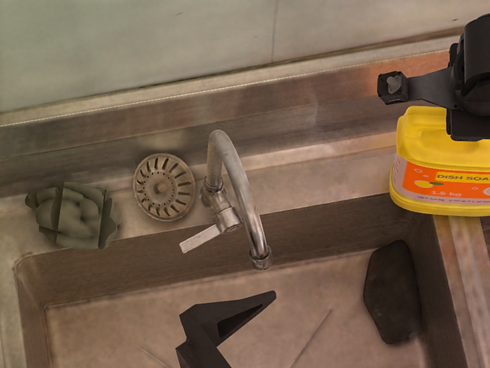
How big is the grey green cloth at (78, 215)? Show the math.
True size ~ 11.3 cm
Edge pixels: (25, 204), (117, 224)
Apparent size = sqrt((117 - 25)**2 + (224 - 204)**2) = 94 px
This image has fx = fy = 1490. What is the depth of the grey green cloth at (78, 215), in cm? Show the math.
Distance = focal length * true size / apparent size = 1490 * 11.3 / 94 = 179.1 cm
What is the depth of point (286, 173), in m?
1.786
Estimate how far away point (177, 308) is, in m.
1.951
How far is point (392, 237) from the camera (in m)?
1.957
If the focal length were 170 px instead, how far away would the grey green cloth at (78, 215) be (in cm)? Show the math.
Distance = focal length * true size / apparent size = 170 * 11.3 / 94 = 20.4 cm
